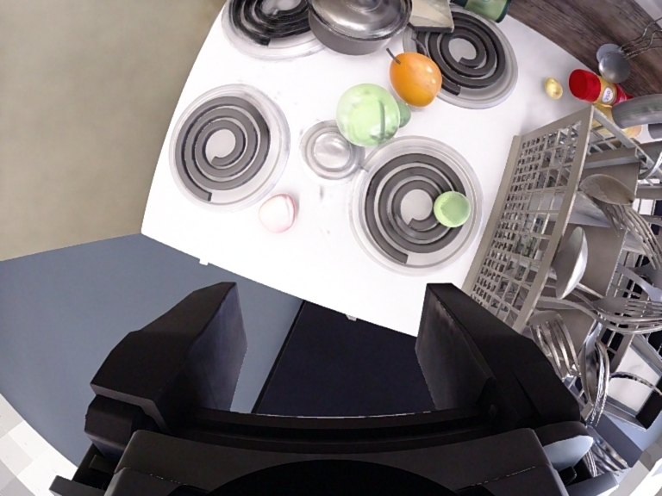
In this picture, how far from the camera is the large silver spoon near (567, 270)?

~0.139 metres.

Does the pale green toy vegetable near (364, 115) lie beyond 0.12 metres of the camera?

Yes.

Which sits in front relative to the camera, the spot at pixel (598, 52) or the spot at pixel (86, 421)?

The spot at pixel (86, 421).

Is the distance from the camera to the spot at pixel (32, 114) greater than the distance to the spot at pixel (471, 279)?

No.

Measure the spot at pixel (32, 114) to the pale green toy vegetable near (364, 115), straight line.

~0.233 metres.

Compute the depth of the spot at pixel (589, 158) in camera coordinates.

~0.190 metres.

